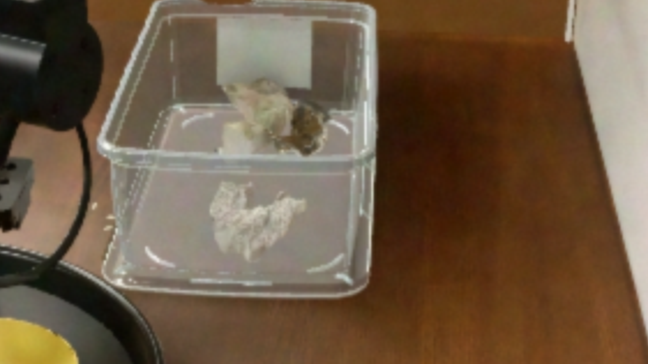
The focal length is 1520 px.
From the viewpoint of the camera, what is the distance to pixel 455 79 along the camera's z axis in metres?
1.410

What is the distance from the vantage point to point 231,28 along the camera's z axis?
1.290 meters

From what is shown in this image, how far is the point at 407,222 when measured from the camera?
1151 mm

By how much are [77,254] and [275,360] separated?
0.198m

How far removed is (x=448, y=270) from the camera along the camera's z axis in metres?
1.085

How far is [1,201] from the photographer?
80.2 centimetres

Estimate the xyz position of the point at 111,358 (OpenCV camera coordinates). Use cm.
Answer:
(-13.4, 11.2, 96.2)

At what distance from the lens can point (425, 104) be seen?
4.445 ft

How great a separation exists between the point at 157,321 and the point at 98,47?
0.295 meters

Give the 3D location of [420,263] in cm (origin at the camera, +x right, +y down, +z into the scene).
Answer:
(6.9, 5.9, 109.3)

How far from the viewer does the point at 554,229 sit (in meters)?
1.147

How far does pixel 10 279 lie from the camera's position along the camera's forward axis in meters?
0.763
